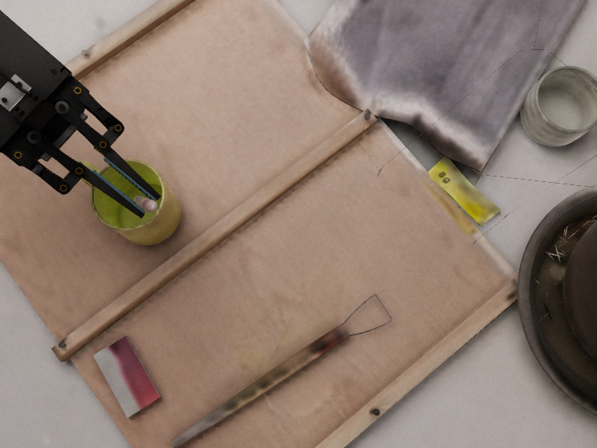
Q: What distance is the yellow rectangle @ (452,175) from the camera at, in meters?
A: 0.730
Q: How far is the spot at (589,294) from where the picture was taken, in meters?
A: 0.580
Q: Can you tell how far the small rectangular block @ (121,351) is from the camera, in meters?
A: 0.679
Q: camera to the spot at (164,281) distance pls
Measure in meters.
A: 0.692
